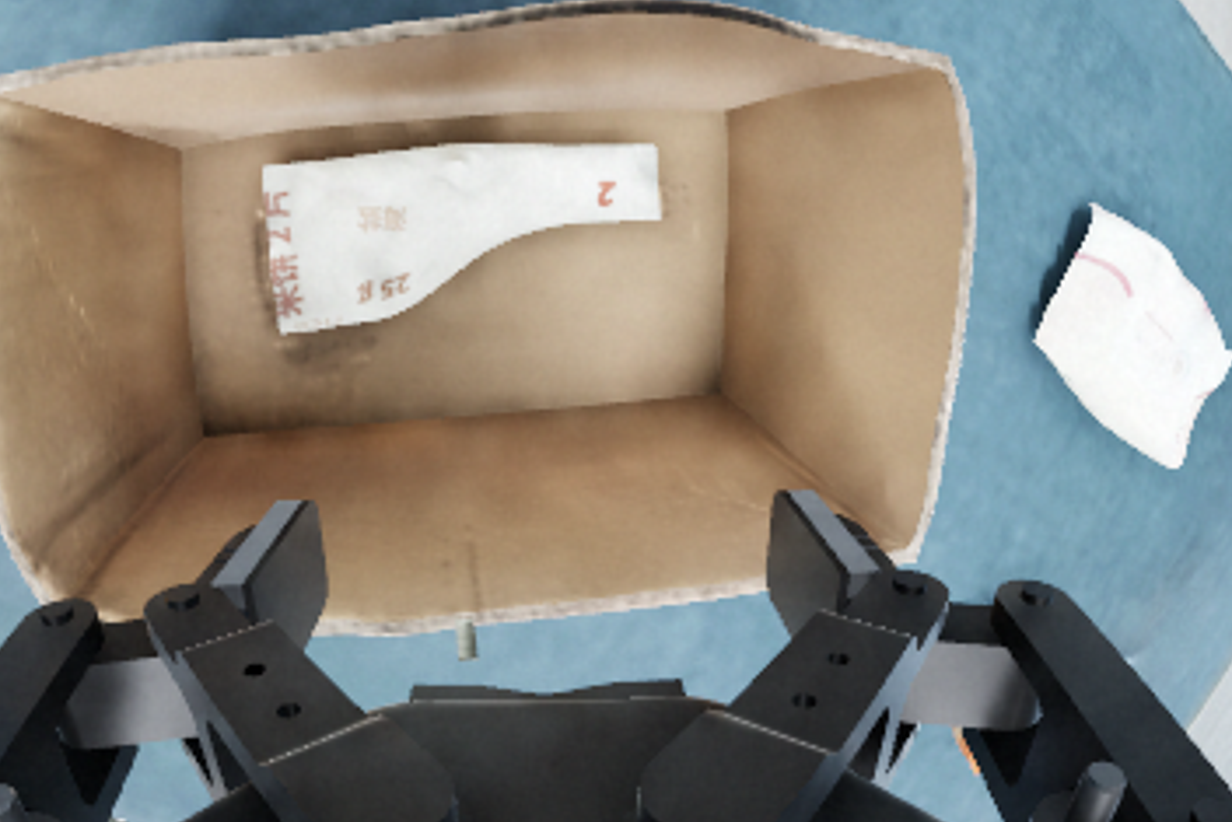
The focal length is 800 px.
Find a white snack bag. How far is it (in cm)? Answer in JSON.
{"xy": [372, 271], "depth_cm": 28.1}
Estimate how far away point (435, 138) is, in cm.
29.0
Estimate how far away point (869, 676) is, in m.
0.075
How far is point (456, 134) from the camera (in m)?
0.291
